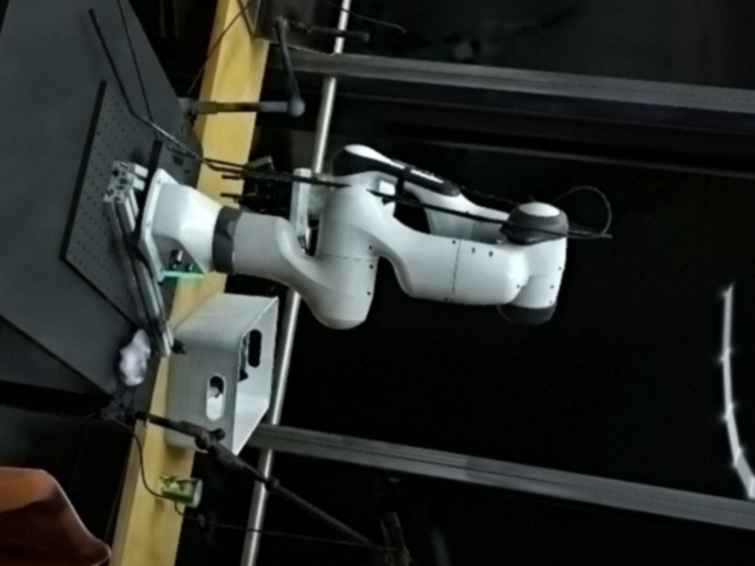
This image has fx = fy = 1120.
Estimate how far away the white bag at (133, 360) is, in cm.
208.6
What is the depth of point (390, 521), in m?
2.05
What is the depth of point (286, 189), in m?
2.27
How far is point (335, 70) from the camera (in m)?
3.00
